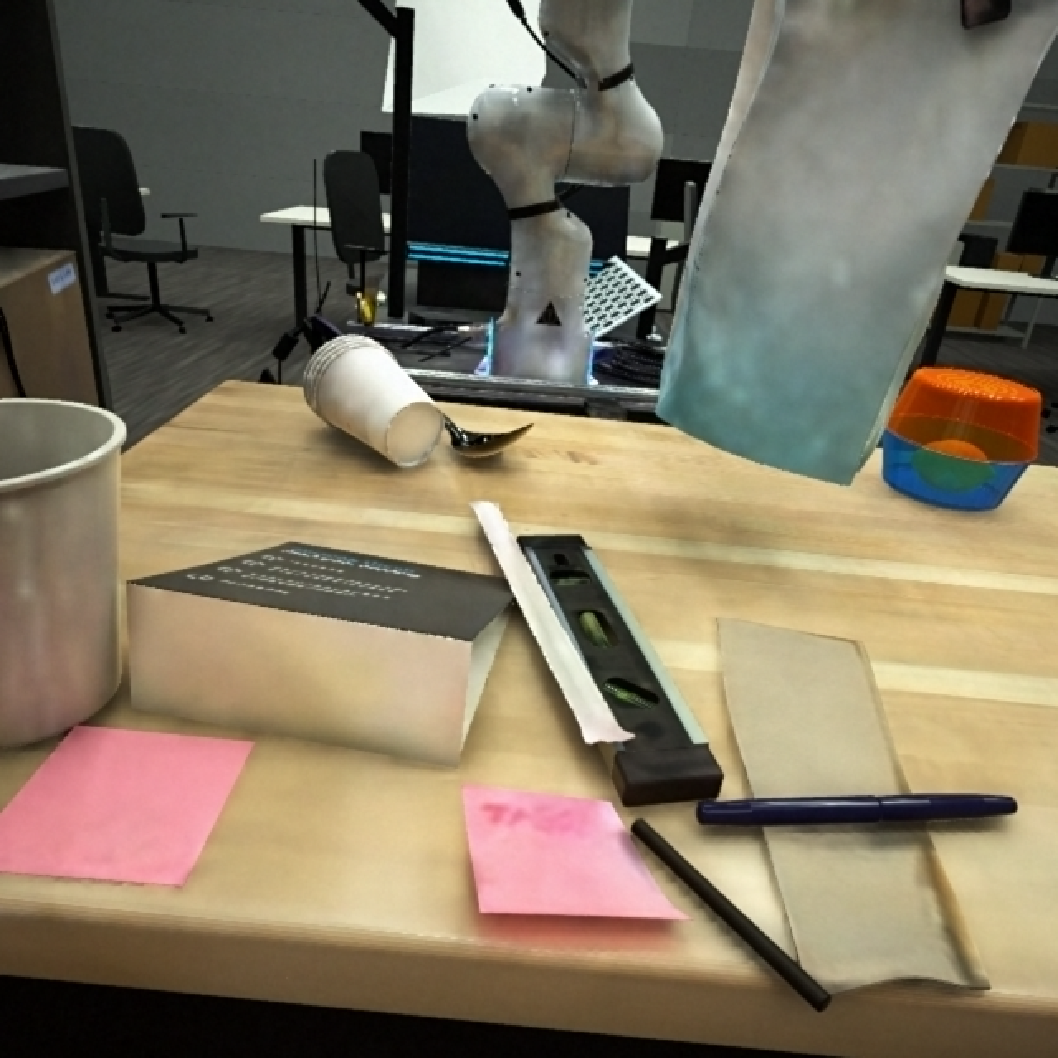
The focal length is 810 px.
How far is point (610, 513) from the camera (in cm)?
60.0
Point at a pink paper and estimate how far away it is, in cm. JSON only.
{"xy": [546, 834], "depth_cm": 31.6}
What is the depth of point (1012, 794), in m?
0.364
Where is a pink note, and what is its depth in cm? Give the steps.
Pixel: (119, 822)
Endpoints: (15, 797), (219, 813)
Span in the image = √((219 − 15)² + (813 − 797)²) = 205 px
Real span ≈ 7.7 cm
Distance = focal length × real span ÷ span in the image = 810 × 7.7 ÷ 205 = 30.4 cm
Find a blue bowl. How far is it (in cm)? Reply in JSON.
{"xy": [981, 495], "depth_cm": 65.7}
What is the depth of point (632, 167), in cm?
105.2
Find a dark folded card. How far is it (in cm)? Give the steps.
Pixel: (344, 612)
Endpoints: (127, 607), (488, 674)
Span in the image = √((488 − 127)² + (674 − 607)²) = 367 px
Real span ≈ 16.7 cm
Distance = focal length × real span ÷ span in the image = 810 × 16.7 ÷ 367 = 36.9 cm
